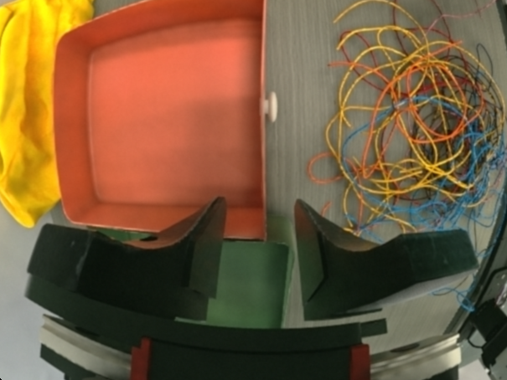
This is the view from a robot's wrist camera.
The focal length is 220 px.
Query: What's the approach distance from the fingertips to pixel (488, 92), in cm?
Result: 8.3
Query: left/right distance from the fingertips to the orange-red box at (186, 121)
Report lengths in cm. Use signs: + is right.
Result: -7.1
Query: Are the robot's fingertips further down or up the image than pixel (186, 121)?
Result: Down
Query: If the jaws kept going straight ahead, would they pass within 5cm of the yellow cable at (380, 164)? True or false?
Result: False
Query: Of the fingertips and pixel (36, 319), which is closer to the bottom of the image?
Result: Pixel (36, 319)
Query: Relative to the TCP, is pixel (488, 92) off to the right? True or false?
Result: True
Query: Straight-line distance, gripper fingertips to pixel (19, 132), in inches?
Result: 9.4
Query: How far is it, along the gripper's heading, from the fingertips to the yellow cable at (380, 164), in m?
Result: 0.057
